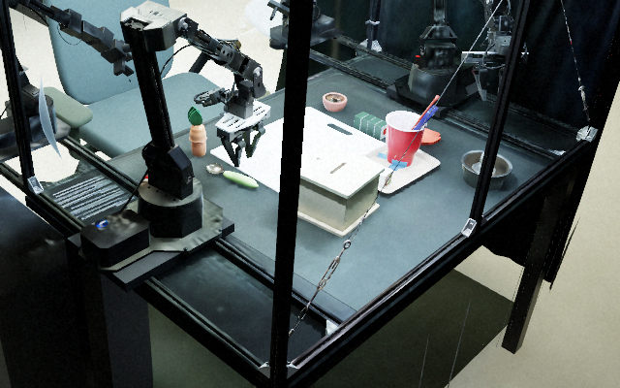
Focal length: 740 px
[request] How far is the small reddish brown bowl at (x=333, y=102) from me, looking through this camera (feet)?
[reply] Around 6.7 ft.
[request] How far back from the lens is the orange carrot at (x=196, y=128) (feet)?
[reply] Around 5.7 ft.
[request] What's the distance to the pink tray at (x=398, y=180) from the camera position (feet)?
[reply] Around 5.7 ft.
